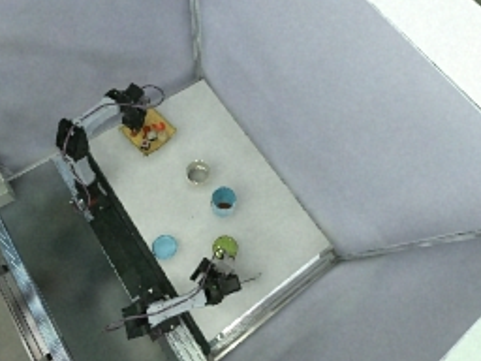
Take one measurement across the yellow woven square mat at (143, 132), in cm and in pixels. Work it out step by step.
Real span ~ 21.0 cm
Edges: (132, 144), (161, 115)
Span in the image = sqrt((161 - 132)**2 + (144 - 115)**2) = 41 px
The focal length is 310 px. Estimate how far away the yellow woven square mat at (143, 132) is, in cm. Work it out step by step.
Distance = focal length * real span / span in the image = 310 * 21.0 / 41 = 158.8 cm
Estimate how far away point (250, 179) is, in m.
1.54
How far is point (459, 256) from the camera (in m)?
0.68
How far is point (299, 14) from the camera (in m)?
0.84
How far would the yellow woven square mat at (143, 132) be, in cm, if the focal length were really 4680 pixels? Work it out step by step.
Distance = focal length * real span / span in the image = 4680 * 21.0 / 41 = 2397.1 cm
